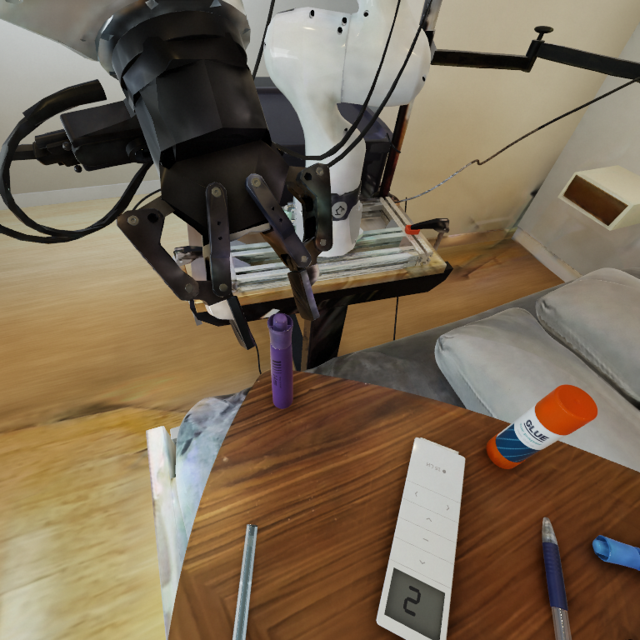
**Question:** What's the camera's distance to the glue stick at <516, 450>?
**Answer:** 269 millimetres

**Question:** How far is the white remote at <434, 512> from me, looking through this camera?
**Answer:** 254 millimetres

**Question:** Determine whether pixel <412, 18> or pixel <612, 280> is closer to the camera.
**Answer:** pixel <412, 18>

**Question:** Estimate the distance from the camera to pixel <320, 362>.
**Answer:** 1034 millimetres

**Question:** From this vantage point, how far off is pixel <360, 555>?
**Answer:** 248 millimetres

**Question:** I'm trying to figure out if pixel <157, 94> or pixel <525, 392> is closer to the camera. Which?
**Answer:** pixel <157, 94>

